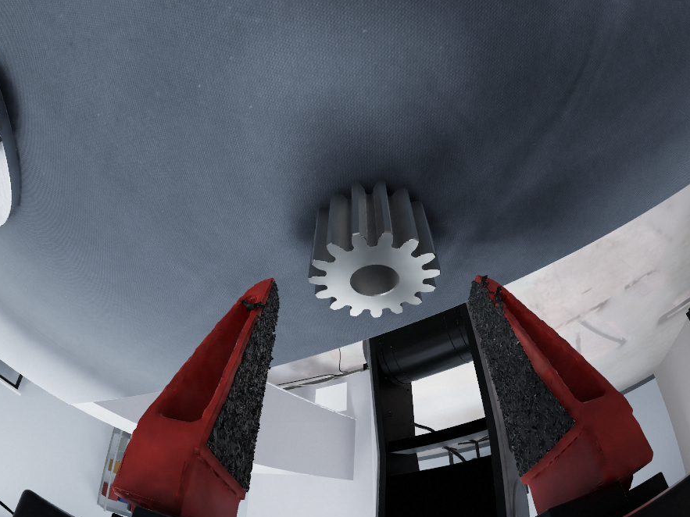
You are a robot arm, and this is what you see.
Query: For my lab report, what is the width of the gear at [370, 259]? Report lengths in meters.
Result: About 0.037 m.
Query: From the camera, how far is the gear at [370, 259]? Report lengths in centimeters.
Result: Its depth is about 9.4 cm.
